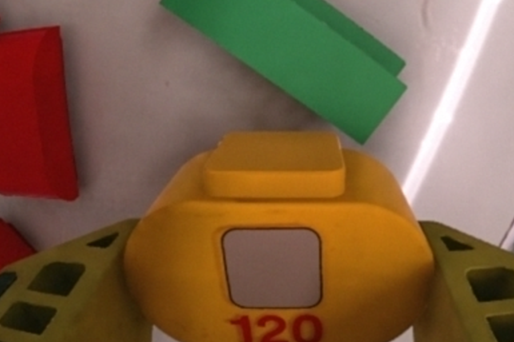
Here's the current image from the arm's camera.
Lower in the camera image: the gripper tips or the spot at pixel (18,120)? the gripper tips
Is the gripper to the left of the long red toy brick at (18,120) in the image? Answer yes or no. no
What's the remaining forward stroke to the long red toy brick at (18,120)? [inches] approximately 1.2 in
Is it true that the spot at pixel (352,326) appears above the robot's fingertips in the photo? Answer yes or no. no
